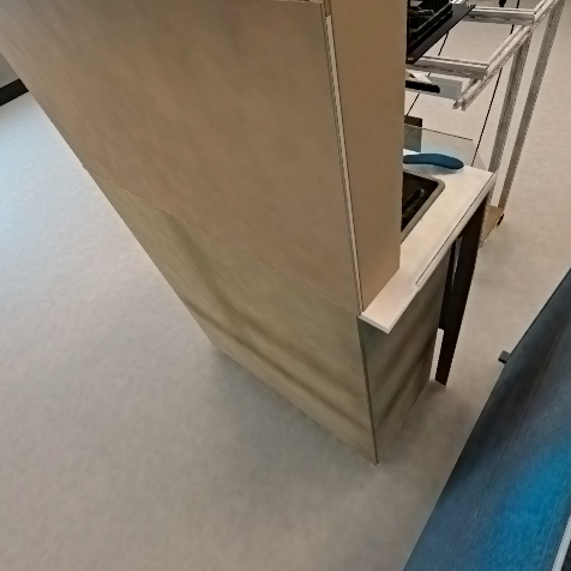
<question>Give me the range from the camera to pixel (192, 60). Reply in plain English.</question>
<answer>It's about 288 mm away.</answer>
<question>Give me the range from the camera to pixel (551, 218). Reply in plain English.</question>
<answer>It's about 1264 mm away.</answer>
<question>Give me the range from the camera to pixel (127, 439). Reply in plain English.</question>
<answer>It's about 1137 mm away.</answer>
